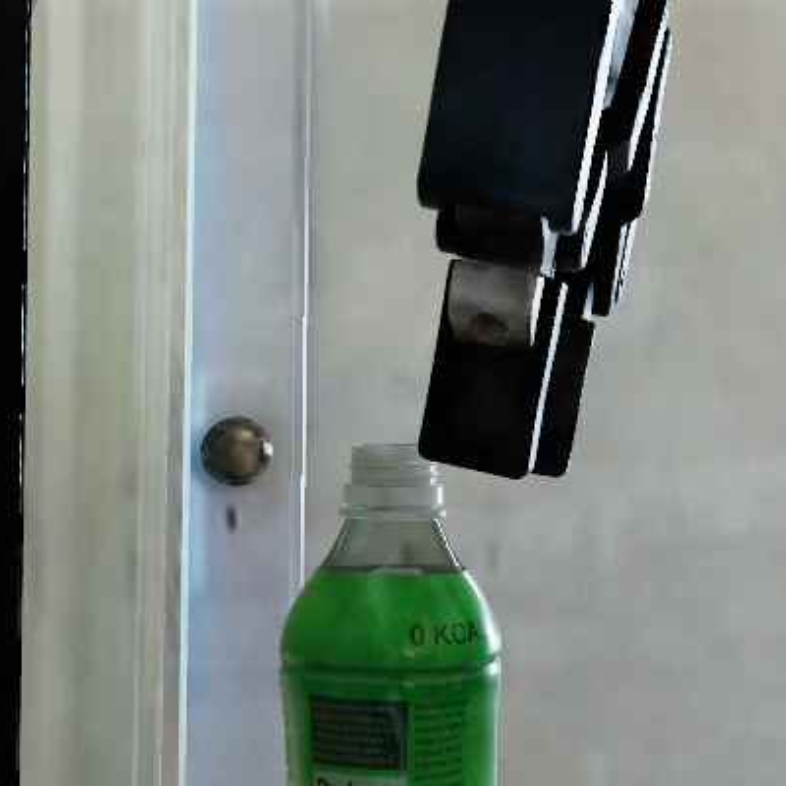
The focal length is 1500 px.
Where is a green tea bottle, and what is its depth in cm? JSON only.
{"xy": [409, 655], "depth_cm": 41.3}
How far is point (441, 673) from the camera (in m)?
0.417
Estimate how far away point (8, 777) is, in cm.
14.2
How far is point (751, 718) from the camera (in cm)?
130.4
